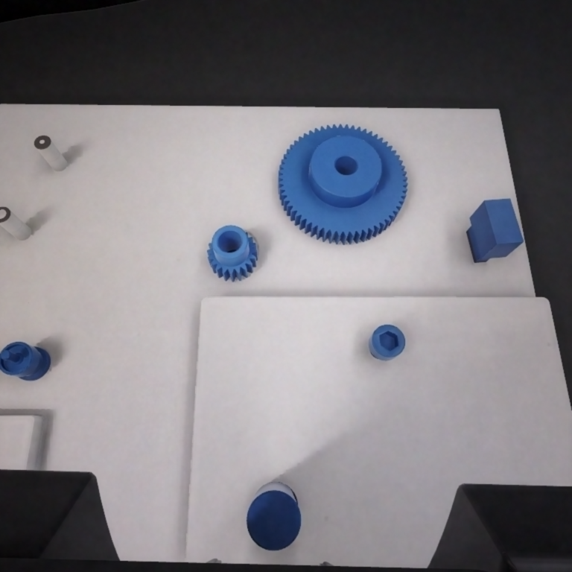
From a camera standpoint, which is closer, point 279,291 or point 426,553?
point 426,553

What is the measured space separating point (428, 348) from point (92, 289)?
15.1 centimetres

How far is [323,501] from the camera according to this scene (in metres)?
0.171

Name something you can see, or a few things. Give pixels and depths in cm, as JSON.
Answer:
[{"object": "blue peg", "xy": [264, 520], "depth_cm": 13.6}, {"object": "small blue stepped cylinder", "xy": [39, 359], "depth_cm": 19.1}, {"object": "small blue gear", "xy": [233, 262], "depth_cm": 20.1}]

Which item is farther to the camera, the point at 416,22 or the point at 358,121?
the point at 416,22

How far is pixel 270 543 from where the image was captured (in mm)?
134

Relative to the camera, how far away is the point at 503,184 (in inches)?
9.23

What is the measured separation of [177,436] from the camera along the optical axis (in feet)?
0.625

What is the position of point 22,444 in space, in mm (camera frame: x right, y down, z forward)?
(-103, 62, 180)

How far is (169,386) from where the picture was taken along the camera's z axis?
197mm

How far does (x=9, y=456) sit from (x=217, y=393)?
0.083 m

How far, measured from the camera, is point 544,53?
272 millimetres

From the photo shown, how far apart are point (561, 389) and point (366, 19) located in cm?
22.8

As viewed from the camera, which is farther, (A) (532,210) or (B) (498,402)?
(A) (532,210)

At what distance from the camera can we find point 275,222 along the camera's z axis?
225 millimetres

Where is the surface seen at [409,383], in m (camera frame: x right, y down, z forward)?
(0.050, 0.040, 0.186)

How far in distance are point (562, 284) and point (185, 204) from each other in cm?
18.8

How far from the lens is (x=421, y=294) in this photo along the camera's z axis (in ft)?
0.701
